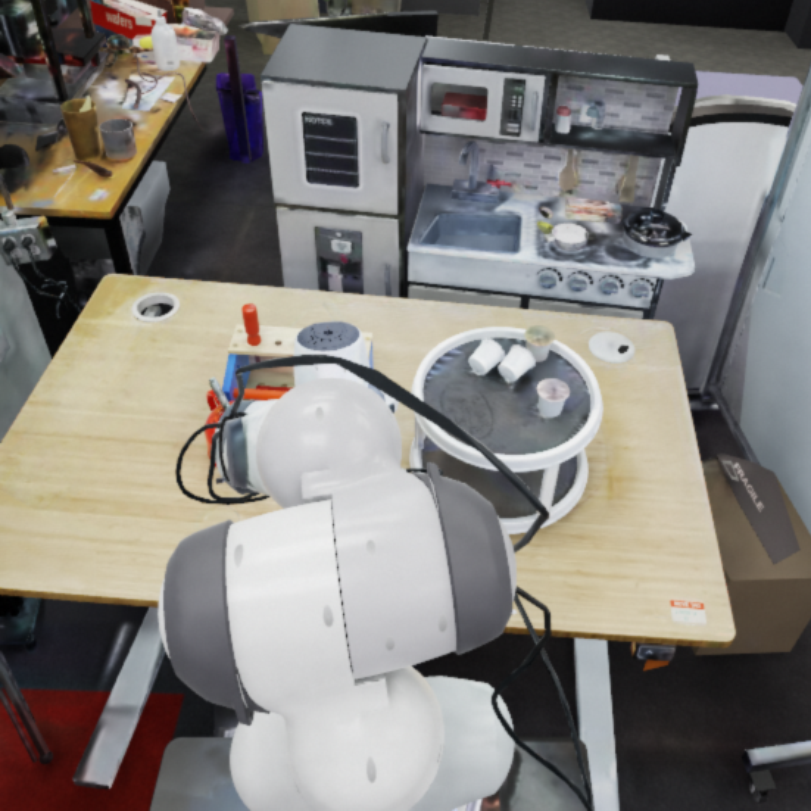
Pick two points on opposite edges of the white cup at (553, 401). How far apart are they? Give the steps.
True span ≈ 5.9 cm
Opposite edges: (553, 378), (553, 416)
Apparent span = 416 − 378 = 38 px
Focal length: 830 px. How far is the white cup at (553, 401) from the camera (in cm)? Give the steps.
Depth = focal length × true span / apparent span = 830 × 5.9 / 38 = 128.9 cm
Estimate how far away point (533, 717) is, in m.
1.951
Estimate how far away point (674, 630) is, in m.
1.234
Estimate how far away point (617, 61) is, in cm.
181.7
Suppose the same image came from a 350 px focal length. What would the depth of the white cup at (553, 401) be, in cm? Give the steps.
Depth = focal length × true span / apparent span = 350 × 5.9 / 38 = 54.3 cm
